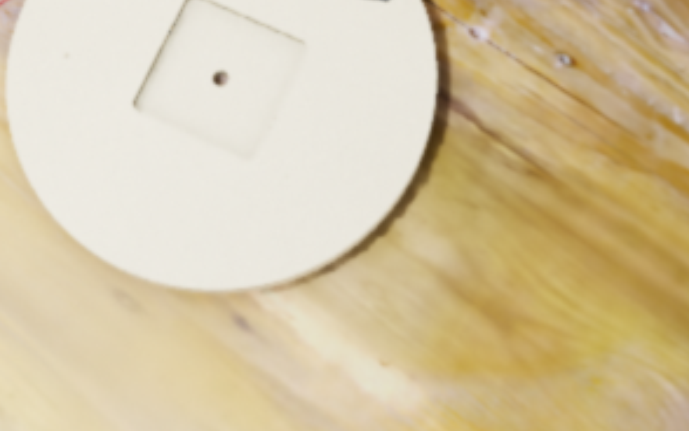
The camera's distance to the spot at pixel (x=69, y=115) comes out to 0.803 meters.
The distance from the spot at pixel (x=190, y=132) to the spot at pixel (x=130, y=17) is 0.064 meters.
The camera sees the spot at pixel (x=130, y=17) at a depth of 0.812 meters.
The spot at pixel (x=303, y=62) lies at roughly 0.805 meters from the camera.
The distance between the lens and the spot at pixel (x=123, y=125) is 0.801 meters.
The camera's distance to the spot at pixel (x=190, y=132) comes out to 0.805 meters.
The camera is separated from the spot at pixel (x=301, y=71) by 0.804 meters.
